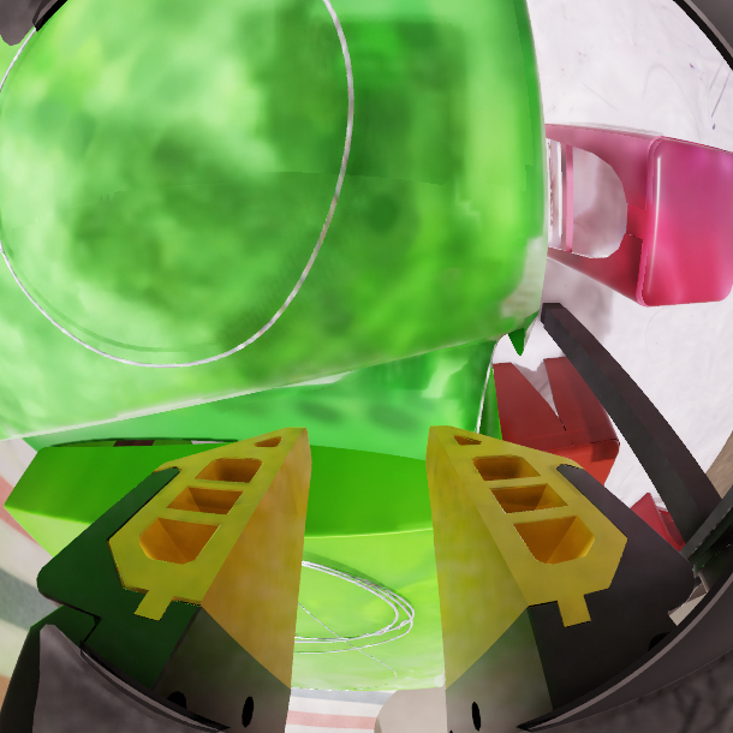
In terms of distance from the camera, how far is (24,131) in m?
0.08

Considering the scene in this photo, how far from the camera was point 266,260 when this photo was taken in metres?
0.12

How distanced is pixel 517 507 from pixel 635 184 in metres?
0.47

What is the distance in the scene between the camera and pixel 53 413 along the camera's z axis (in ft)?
0.50

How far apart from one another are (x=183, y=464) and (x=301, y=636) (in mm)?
388

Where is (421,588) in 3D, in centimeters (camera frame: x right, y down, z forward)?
(4.3, 17.3, 26.1)

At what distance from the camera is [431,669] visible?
44.9 centimetres

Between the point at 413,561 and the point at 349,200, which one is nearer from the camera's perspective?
the point at 349,200

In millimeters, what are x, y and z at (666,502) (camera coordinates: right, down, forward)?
(334, 151, 313)

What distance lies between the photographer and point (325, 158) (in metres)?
0.10

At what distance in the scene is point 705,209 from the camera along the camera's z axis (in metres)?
0.31

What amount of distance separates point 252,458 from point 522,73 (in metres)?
0.12

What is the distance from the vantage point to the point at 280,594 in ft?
0.21

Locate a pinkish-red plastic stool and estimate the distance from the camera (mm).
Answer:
(662, 182), 303 mm

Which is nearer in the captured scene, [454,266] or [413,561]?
[454,266]

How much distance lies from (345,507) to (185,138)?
8.58 inches

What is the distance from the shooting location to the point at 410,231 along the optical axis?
10.9cm
